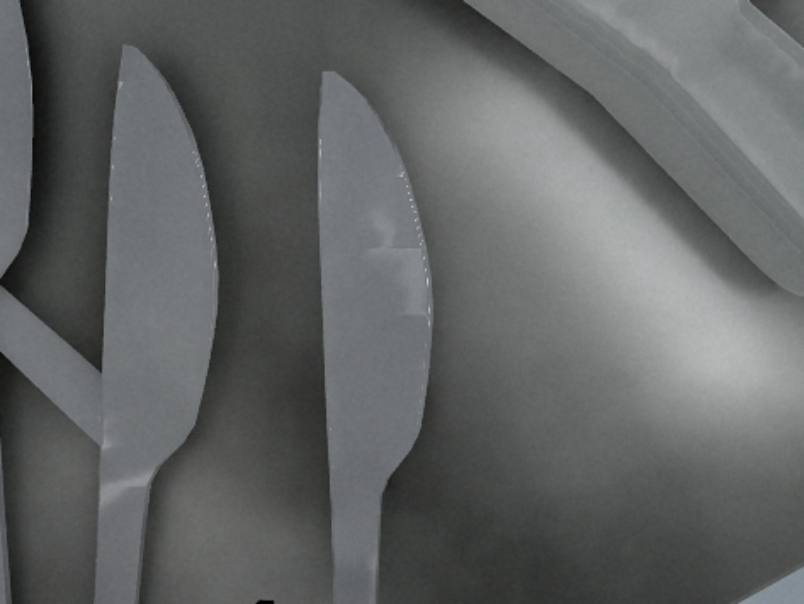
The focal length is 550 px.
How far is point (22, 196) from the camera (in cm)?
9.1
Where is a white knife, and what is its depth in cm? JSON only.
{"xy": [366, 434], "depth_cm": 10.4}
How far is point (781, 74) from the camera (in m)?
0.070
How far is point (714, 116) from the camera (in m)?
0.072
